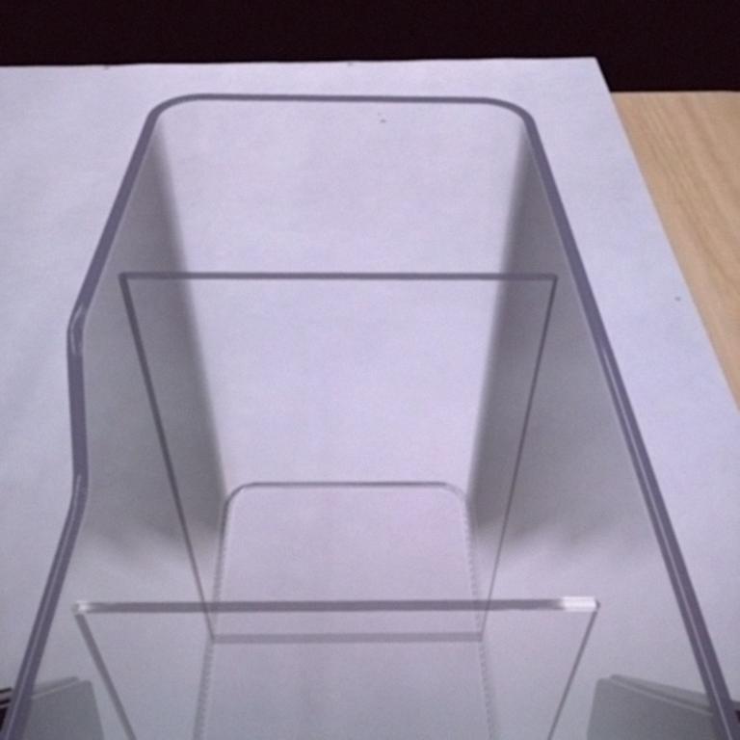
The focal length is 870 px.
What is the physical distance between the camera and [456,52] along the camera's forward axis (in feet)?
4.144

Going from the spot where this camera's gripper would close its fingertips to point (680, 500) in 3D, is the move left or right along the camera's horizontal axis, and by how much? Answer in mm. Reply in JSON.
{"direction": "right", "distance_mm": 86}

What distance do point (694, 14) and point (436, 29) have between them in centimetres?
37.0

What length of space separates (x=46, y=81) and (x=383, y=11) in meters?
0.890

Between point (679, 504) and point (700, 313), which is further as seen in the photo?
point (700, 313)

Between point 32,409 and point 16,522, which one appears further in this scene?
point 32,409

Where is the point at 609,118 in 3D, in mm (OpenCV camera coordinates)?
(109, -114, 395)

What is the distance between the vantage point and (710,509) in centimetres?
22.8

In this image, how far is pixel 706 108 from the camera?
0.445 meters

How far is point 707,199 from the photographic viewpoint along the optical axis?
0.379 metres

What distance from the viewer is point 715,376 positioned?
10.48 inches

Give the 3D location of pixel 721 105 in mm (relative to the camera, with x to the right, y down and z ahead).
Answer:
(181, -137, 447)

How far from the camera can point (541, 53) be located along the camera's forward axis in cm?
126.9

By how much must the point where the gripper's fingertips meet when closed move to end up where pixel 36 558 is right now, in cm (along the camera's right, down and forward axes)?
(-8.2, 1.2, 11.5)

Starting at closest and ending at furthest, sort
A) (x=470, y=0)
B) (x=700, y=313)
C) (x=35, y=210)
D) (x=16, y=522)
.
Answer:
(x=16, y=522), (x=700, y=313), (x=35, y=210), (x=470, y=0)

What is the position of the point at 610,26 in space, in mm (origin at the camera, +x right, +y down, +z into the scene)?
(347, -496, 1251)

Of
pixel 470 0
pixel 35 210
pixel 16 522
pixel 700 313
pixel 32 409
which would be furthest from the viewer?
pixel 470 0

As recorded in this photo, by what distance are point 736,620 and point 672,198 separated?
0.227 meters

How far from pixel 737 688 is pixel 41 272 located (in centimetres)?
25.7

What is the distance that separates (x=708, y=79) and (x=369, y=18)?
1.694 ft

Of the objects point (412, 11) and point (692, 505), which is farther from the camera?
point (412, 11)

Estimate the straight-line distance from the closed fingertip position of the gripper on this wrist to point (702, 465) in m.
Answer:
0.165

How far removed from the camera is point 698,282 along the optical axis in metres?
0.335

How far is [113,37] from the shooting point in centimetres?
122.7

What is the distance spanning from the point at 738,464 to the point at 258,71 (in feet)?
1.023

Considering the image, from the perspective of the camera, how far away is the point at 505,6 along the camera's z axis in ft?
4.016
